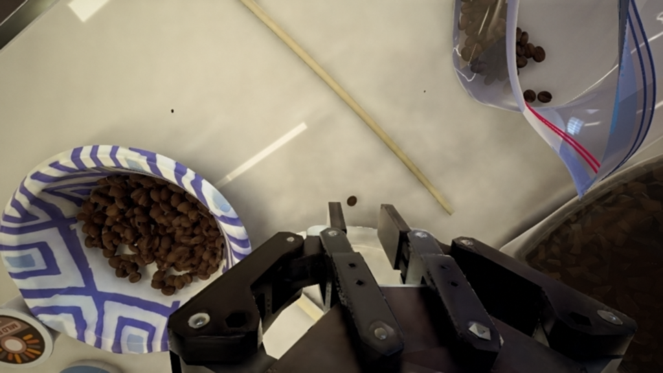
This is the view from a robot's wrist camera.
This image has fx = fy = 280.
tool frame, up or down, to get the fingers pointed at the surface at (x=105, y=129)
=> up
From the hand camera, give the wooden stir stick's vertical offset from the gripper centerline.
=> up: 9.1 centimeters
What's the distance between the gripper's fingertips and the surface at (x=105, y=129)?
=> 18.0 centimeters
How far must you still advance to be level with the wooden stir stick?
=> 4.6 centimeters
